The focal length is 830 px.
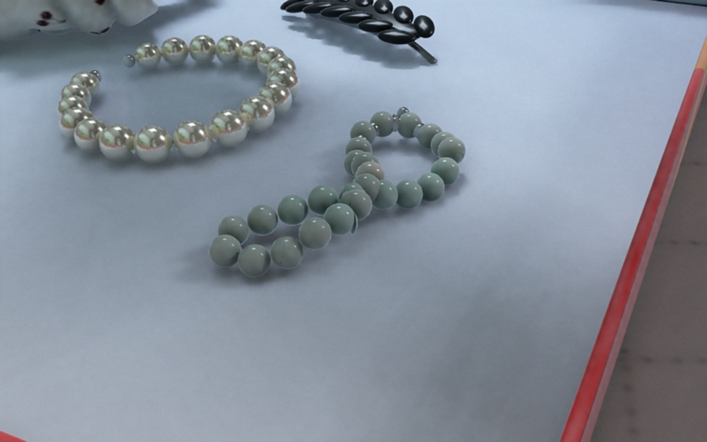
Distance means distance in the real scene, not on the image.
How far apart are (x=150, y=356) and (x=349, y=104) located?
0.338 ft

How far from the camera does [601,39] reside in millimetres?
254

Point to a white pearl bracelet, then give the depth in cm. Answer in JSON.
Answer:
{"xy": [117, 148], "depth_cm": 19.3}

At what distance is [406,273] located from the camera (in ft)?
0.506

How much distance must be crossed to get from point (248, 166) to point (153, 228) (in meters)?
0.031

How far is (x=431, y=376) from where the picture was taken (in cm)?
13.0

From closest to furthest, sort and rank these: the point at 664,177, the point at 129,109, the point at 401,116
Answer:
the point at 664,177, the point at 401,116, the point at 129,109

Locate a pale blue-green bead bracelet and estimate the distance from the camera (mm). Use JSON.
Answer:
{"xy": [355, 199], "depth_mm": 160}

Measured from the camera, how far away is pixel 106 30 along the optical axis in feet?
0.874

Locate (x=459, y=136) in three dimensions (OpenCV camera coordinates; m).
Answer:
(0.026, -0.021, 0.201)

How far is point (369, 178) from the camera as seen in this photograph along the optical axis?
0.166m

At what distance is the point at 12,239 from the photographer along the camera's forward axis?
17.2 cm

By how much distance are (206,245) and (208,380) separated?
1.58 inches

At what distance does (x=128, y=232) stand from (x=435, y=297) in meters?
0.067

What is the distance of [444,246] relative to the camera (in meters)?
0.161

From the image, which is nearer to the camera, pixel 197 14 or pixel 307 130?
pixel 307 130

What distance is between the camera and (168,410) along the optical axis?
0.127 m

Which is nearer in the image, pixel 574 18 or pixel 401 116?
pixel 401 116

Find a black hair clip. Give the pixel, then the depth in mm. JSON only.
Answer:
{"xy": [395, 34], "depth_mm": 240}

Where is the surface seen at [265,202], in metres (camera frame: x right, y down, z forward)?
(-0.019, -0.004, 0.179)
